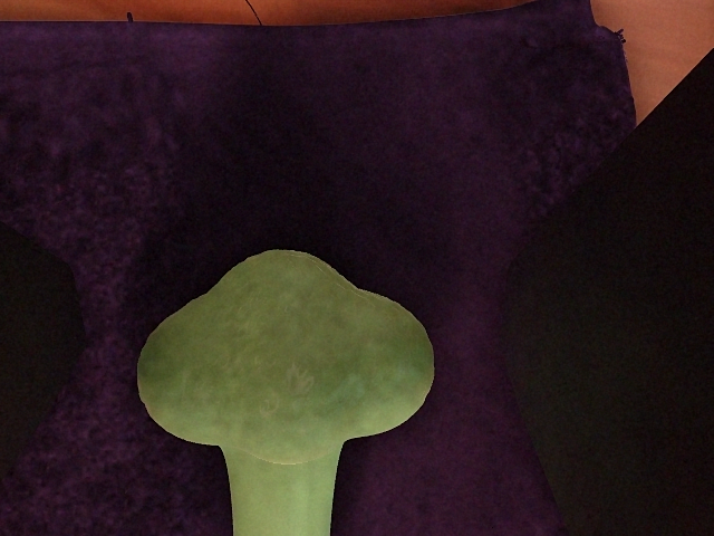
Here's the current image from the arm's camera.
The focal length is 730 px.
Estimate depth: the spot at pixel 591,509.
6.1 cm
Nearer to camera: the spot at pixel 229,55, or the green vegetable at 293,328?
The green vegetable at 293,328
is the spot at pixel 548,248 nearer to camera compared to the spot at pixel 175,241
Yes
What's the as-the-crow-flies distance from the green vegetable at 293,328 to the spot at pixel 358,116?
4.3 cm
Has the spot at pixel 358,116 got more than 5 cm of space between it and the camera?
Yes
How far would I have to move to get from the spot at pixel 591,509 to the spot at pixel 510,313 in a straight line?
3.0 cm
Measure how far the spot at pixel 548,248 and the spot at pixel 175,241 are from each other.
5.6 cm
